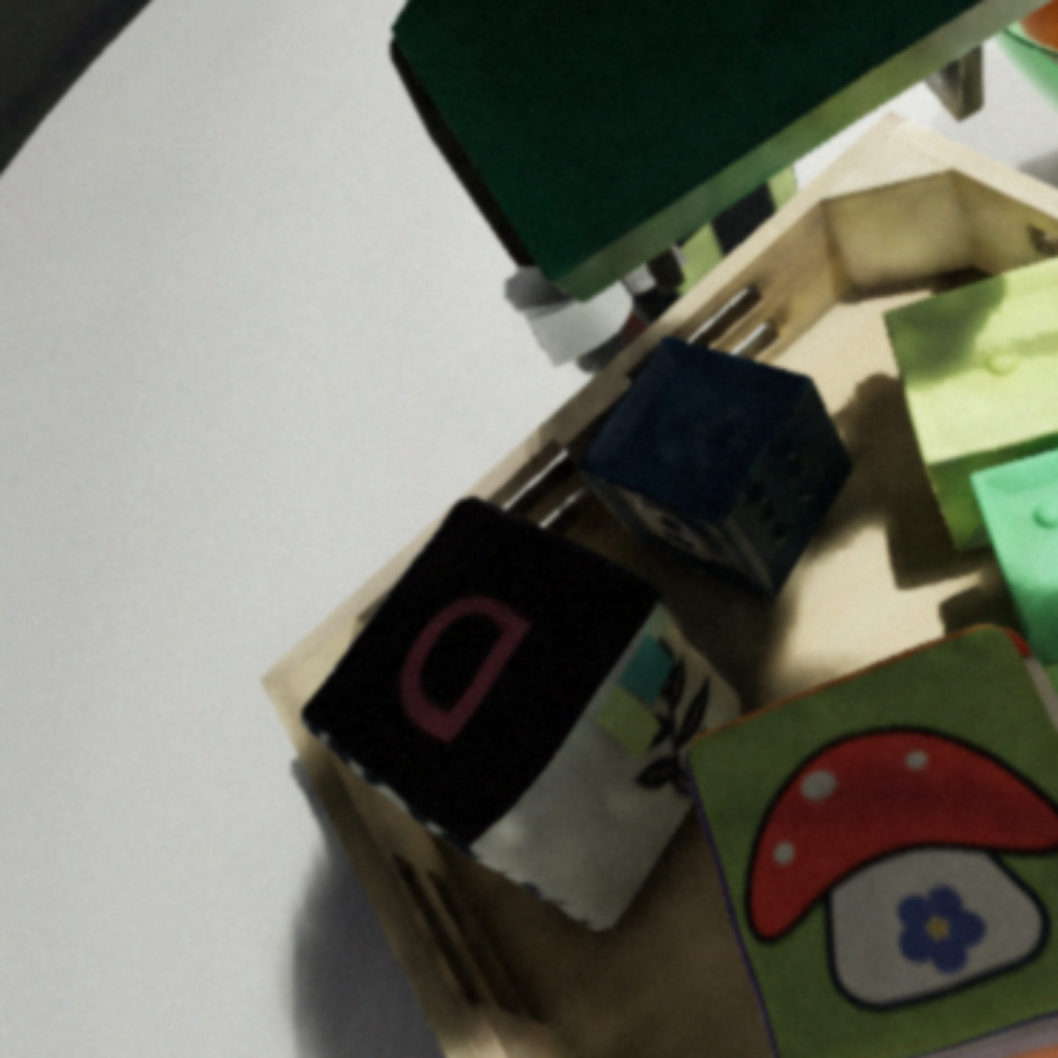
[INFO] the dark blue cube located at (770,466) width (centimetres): 7.5
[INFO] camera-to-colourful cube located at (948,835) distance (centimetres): 22.2
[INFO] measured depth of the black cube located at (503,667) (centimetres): 29.1
